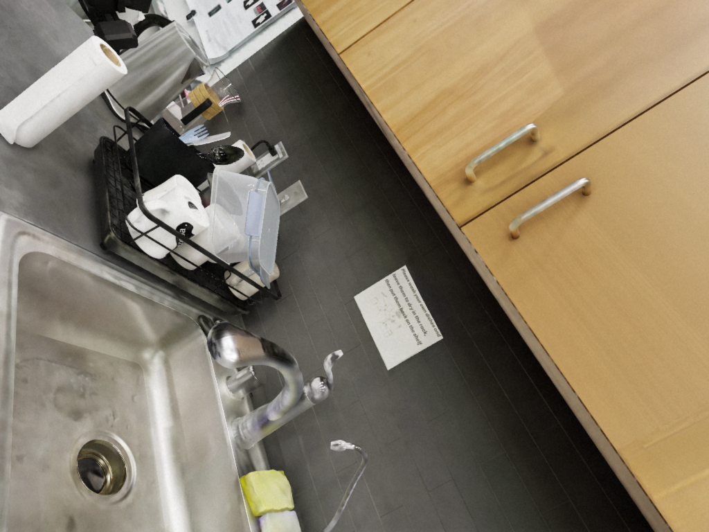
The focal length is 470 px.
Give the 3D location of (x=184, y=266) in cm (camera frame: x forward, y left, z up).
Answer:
(88.7, 32.3, -0.1)

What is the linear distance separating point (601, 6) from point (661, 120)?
0.221 metres

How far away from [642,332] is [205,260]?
724 millimetres

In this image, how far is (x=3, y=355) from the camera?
1.693ft

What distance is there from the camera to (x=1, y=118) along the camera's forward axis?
2.352 feet

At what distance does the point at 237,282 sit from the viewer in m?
0.955

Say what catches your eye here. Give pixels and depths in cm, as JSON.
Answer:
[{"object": "yellow sponge", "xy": [269, 487], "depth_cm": 77.2}, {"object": "tap spout", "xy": [243, 350], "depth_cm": 59.3}, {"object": "serving spoon", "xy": [230, 152], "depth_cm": 101.1}, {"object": "white paper towel roll", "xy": [88, 59], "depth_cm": 69.5}, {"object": "black dish rack", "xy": [245, 278], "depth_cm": 92.5}]

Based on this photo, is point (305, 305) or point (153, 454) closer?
point (153, 454)

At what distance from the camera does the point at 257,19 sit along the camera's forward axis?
1.840 metres

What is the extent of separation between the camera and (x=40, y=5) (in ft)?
3.570

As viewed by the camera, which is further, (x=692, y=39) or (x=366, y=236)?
(x=366, y=236)

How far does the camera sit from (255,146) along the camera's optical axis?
1.227 meters

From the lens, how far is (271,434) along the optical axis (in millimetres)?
921

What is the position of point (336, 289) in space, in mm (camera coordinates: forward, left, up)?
(1021, 40, -52)

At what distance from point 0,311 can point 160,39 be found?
793 mm

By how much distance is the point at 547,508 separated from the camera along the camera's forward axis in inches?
27.71

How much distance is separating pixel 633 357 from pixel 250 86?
1.330m

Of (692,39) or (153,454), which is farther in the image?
(153,454)
